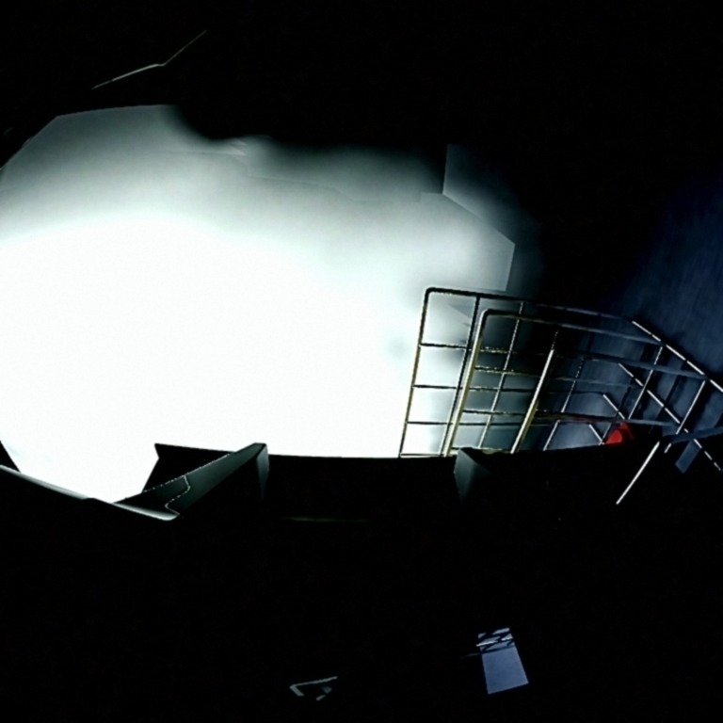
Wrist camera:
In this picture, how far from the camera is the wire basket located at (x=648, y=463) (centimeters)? 7.6 centimeters
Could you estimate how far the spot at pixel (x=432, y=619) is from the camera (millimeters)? 142 millimeters
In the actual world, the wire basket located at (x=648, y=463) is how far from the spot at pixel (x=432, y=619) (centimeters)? 13.5 centimeters
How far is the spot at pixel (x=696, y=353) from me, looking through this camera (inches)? 5.0 inches
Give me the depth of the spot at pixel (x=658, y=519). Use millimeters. 33 millimeters
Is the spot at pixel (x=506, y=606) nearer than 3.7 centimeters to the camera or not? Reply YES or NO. NO
